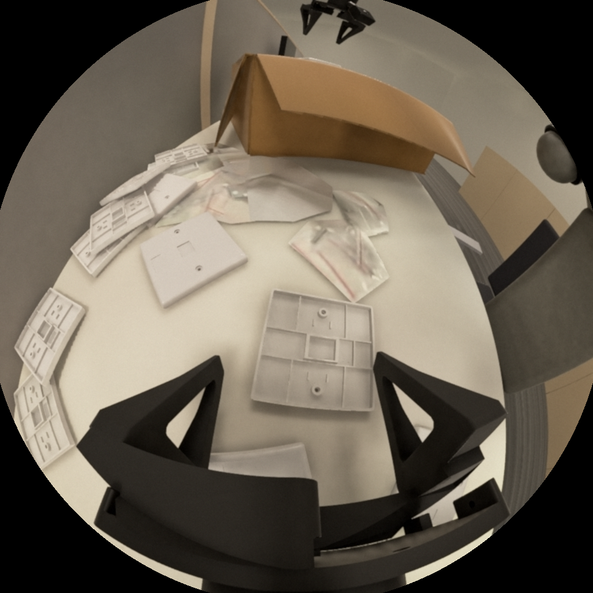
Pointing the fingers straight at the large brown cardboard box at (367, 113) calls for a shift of 94 mm right and 222 mm up.
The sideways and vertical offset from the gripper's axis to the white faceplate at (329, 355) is 24 mm right and 23 mm down.
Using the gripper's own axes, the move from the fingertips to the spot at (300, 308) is 2 mm right, 2 mm up and 64 mm forward.
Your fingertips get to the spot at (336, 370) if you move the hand 29 mm right, 30 mm down and 24 mm forward.
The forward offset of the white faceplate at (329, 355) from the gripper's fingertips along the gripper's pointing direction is 33 mm.
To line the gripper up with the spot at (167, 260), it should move 121 mm left and 42 mm up.
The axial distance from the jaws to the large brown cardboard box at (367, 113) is 189 mm.
